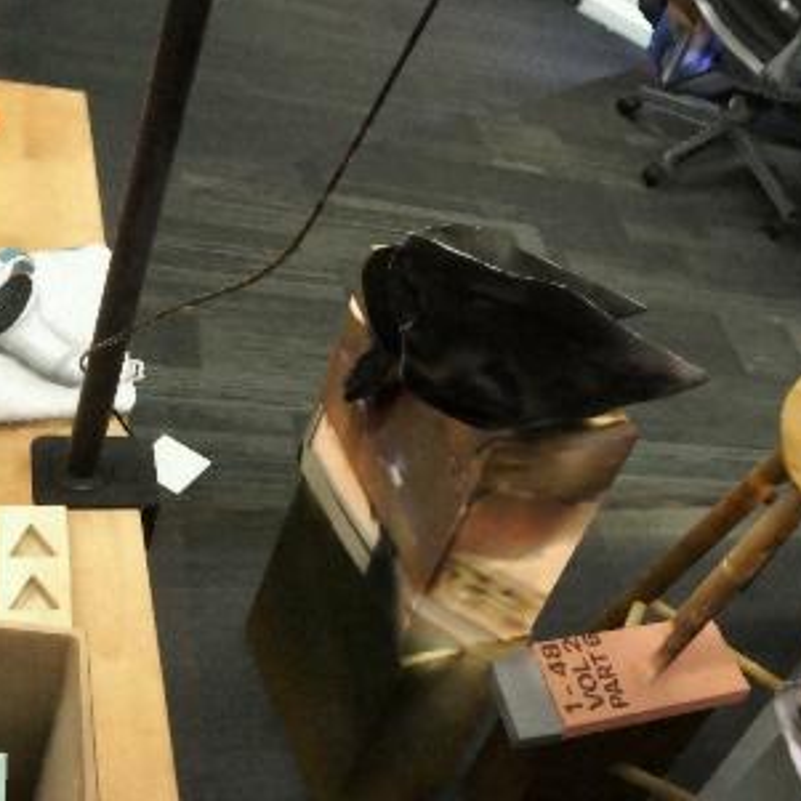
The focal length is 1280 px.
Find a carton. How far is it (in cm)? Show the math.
Pixel: (296, 621)
Endpoints: (255, 601), (468, 747)
Apparent size = √((468 - 255)² + (747 - 601)²) = 258 px
Real size ≈ 39.5 cm
Depth = focal length × real size / apparent size = 1280 × 39.5 / 258 = 196.0 cm
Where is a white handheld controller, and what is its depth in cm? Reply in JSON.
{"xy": [19, 318], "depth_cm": 110.6}
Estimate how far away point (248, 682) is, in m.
1.95
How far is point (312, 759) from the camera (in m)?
1.83
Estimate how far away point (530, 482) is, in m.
1.47
